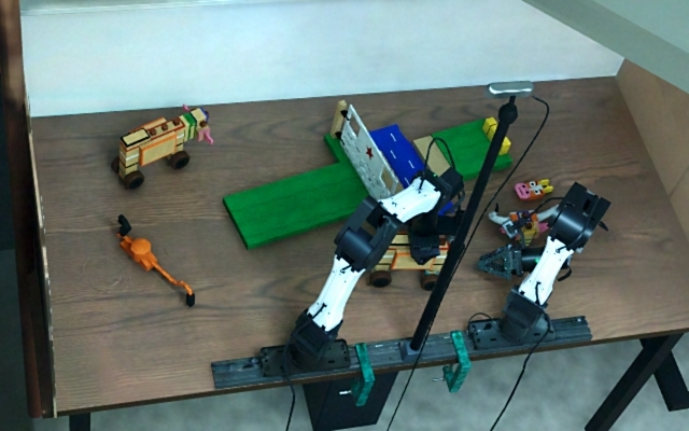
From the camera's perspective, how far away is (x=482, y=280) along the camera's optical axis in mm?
3043

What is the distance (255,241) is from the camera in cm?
296.9

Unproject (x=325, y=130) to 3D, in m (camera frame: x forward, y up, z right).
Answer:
(3.231, 0.219, -0.049)

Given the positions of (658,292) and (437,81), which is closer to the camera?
(658,292)

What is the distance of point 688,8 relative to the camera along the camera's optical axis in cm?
111.0

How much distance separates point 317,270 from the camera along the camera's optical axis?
2978 millimetres

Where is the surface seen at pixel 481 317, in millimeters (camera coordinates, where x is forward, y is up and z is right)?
(2982, -243, 328)

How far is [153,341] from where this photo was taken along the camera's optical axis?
2.797 meters

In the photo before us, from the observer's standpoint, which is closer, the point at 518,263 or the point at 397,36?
the point at 518,263

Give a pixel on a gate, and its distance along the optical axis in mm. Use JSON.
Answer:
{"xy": [373, 157], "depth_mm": 3017}

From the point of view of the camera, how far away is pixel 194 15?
293.3 cm

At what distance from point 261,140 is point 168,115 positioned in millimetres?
243

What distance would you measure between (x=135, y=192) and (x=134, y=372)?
487mm

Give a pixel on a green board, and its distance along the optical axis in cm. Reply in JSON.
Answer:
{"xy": [331, 186], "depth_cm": 310.1}

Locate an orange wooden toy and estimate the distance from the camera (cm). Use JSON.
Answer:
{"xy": [146, 256], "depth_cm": 288.3}

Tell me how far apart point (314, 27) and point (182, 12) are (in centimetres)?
34.0

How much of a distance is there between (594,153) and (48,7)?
1469mm

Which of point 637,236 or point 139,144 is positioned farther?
point 637,236

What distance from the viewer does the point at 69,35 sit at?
2.890 metres

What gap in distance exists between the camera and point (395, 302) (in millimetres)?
2965
